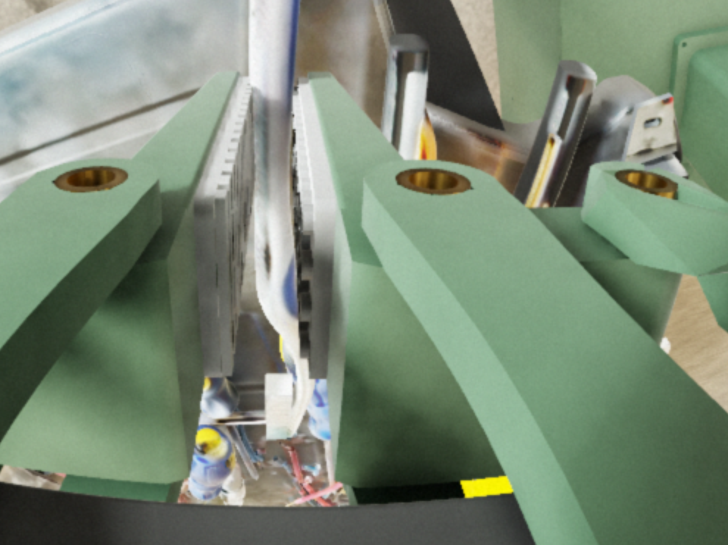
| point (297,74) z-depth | 18 centimeters. |
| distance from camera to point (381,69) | 18 centimeters. |
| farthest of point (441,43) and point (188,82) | Point (441,43). |
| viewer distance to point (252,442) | 35 centimeters. |
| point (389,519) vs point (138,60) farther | Point (138,60). |
